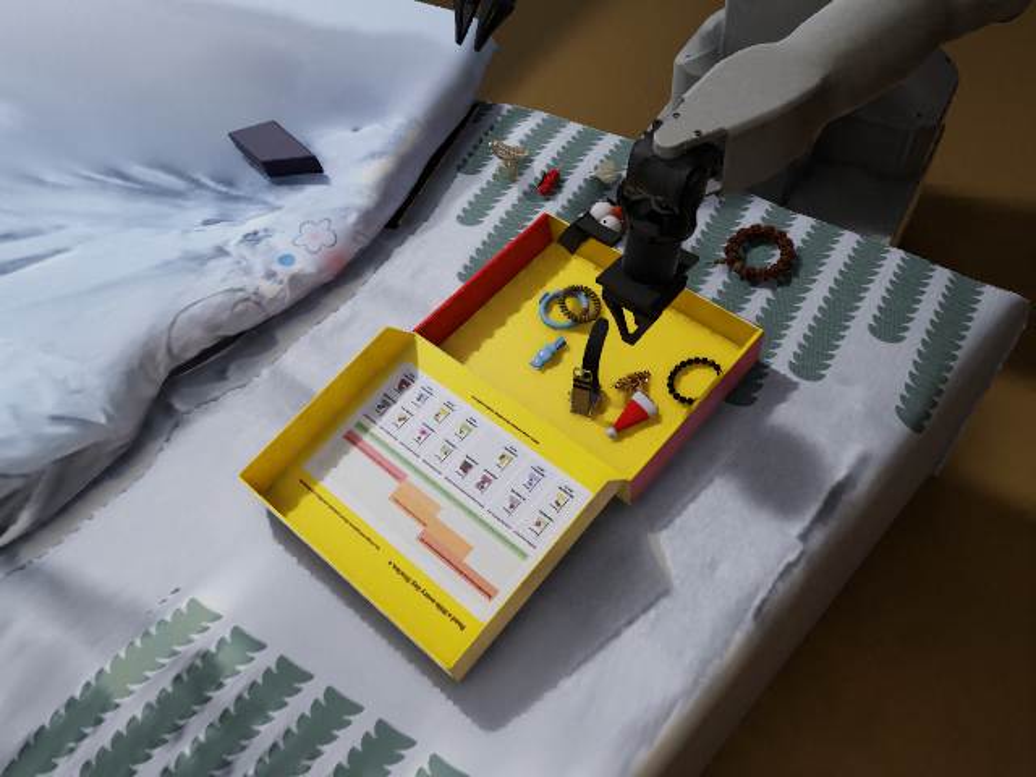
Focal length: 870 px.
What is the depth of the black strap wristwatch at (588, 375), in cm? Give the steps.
True size ≈ 11.9 cm
Opposite edges: (581, 414), (601, 317)
Size in pixels = √((601 - 581)² + (414 - 317)²) = 99 px
Distance = focal length × true size / size in pixels = 870 × 11.9 / 99 = 104.6 cm
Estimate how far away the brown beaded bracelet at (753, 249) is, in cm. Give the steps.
True size ≈ 9.4 cm
Opposite edges: (730, 236), (789, 269)
Size in pixels = √((789 - 730)² + (269 - 236)²) = 68 px
Distance = focal length × true size / size in pixels = 870 × 9.4 / 68 = 120.3 cm
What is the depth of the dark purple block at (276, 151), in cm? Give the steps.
True size ≈ 6.5 cm
Opposite edges: (261, 169), (291, 135)
Size in pixels = √((291 - 261)² + (169 - 135)²) = 45 px
Distance = focal length × true size / size in pixels = 870 × 6.5 / 45 = 125.7 cm
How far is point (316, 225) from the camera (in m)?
1.217
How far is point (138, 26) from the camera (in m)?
1.499
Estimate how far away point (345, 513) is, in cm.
97.7
